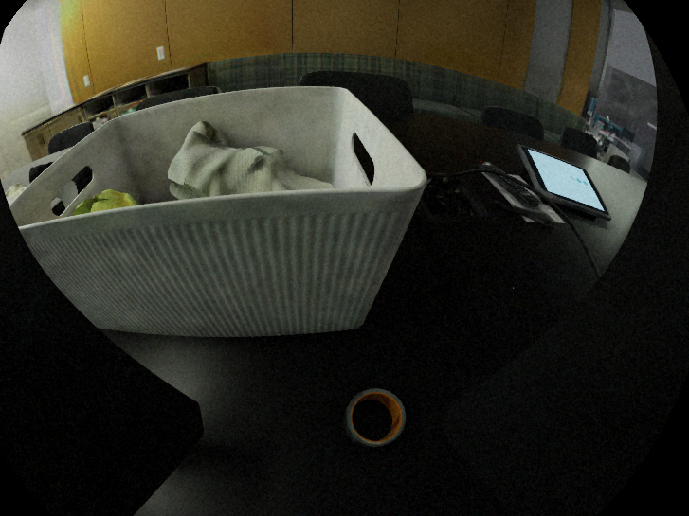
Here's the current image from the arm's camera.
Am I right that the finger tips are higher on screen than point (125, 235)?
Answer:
no
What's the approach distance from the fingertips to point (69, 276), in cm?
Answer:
about 8.1 cm
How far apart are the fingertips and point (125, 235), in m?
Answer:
about 0.144 m
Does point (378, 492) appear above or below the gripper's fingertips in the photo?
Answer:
below
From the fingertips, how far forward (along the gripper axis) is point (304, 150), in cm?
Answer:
about 30.9 cm
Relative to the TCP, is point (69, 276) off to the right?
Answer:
no
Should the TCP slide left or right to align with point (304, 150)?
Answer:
left
